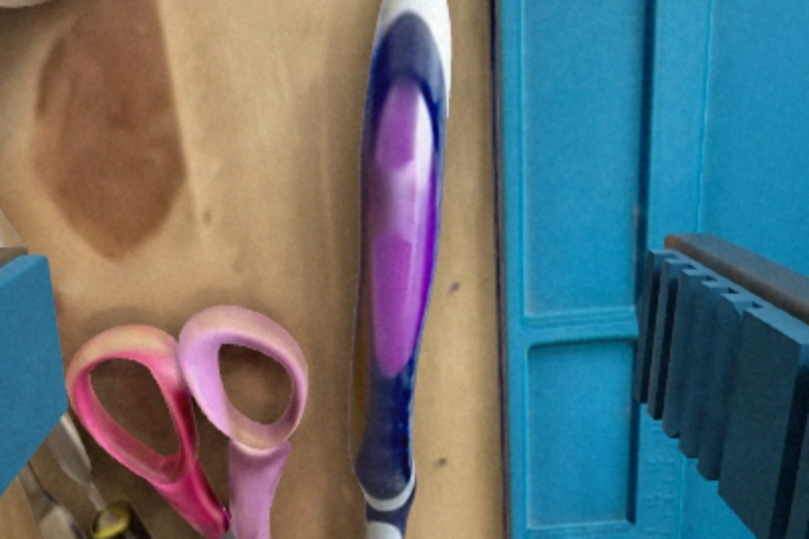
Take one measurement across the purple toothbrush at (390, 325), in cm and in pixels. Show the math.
Real span ≈ 1.5 cm
Edges: (354, 323), (424, 328)
Apparent span = √((424 - 354)² + (328 - 323)²) = 70 px
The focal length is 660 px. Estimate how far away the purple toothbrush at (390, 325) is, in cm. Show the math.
Distance = focal length × real span / apparent span = 660 × 1.5 / 70 = 14.1 cm
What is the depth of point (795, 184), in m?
0.145
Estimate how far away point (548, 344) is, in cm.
15.2
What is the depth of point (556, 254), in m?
0.148
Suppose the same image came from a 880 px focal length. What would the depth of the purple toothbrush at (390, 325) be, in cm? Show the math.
Distance = focal length × real span / apparent span = 880 × 1.5 / 70 = 18.9 cm
